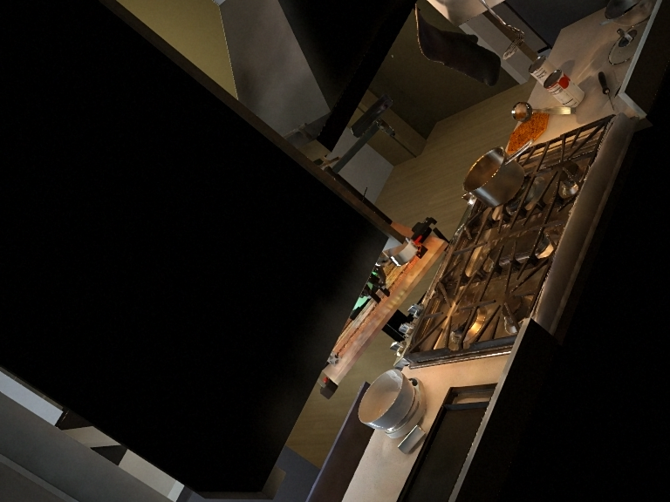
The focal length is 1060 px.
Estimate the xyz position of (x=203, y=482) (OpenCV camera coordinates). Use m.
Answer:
(-0.283, 0.499, 2.274)

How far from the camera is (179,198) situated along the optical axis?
84.74 inches

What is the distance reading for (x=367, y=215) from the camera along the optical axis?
2.380m

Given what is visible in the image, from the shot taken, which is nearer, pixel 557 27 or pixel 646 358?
pixel 646 358

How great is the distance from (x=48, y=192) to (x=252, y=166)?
17.79 inches

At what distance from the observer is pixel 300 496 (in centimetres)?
416.6

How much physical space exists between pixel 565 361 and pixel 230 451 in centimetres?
95.0

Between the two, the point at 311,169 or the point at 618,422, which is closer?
the point at 311,169

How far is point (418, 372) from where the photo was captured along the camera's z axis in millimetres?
3076

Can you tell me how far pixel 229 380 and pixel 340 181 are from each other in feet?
5.993

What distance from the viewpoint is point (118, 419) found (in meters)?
2.147

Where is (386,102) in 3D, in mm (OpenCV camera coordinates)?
(170, -496, 3524)

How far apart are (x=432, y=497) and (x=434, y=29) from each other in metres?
1.317

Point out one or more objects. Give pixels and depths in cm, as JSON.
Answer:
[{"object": "silver pot", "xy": [494, 166], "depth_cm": 329.4}, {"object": "dark oven mitt", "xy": [440, 44], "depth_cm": 300.5}, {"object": "metal ladle", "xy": [525, 112], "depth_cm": 354.8}]

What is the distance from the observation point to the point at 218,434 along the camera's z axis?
6.890 feet

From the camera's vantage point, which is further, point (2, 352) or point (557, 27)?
point (557, 27)

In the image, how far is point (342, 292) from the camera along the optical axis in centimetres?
232.2

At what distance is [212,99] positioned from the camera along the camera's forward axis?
7.343ft
